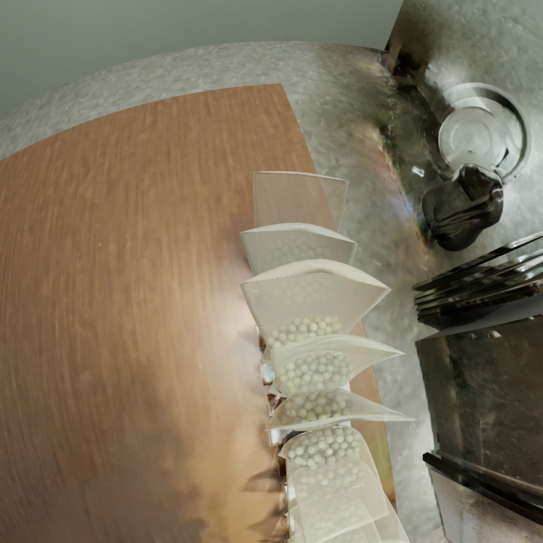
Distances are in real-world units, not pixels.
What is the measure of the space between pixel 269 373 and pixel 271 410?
37mm

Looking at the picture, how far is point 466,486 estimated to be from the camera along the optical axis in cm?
60.4

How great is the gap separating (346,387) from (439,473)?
107.4 centimetres

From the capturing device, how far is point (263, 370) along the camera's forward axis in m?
0.256

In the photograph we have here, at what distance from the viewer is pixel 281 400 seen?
24.8 centimetres

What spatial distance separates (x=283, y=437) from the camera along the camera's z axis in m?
0.237

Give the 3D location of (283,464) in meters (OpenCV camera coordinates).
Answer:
(0.011, 0.190, 0.228)

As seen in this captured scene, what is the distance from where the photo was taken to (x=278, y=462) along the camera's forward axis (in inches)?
8.98

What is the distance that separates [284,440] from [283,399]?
0.143 feet

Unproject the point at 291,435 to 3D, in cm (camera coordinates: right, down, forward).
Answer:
(2.0, 15.9, 23.8)

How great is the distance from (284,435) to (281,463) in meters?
0.032

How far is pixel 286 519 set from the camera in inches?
8.16

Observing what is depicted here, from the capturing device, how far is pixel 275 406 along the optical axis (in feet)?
0.807

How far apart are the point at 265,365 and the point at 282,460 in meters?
0.101

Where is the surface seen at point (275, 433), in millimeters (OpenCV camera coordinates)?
(4, 156, 238)

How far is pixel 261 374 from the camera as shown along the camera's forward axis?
0.835 feet

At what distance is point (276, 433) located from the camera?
0.779 ft
